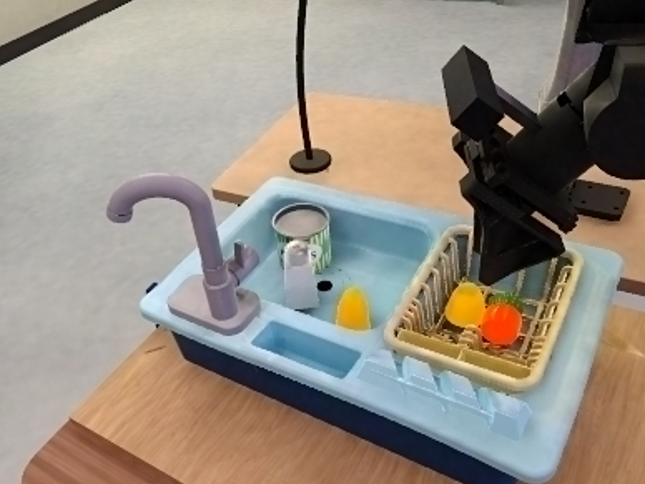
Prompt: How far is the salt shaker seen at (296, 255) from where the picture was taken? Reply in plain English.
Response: The salt shaker seen at (296, 255) sits 608 millimeters from the camera.

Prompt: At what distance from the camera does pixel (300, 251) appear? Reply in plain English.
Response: Measured from the camera, pixel (300, 251) is 608 millimeters away.

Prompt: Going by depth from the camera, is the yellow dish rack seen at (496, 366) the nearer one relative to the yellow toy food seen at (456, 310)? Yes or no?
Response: Yes.

